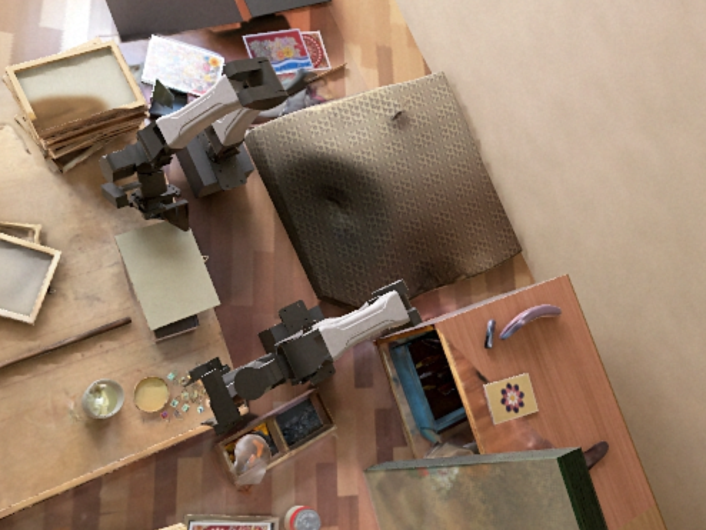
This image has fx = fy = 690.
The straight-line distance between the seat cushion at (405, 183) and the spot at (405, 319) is 0.7 metres.
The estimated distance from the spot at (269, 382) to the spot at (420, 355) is 0.8 metres.
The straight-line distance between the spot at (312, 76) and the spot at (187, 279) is 0.8 metres.
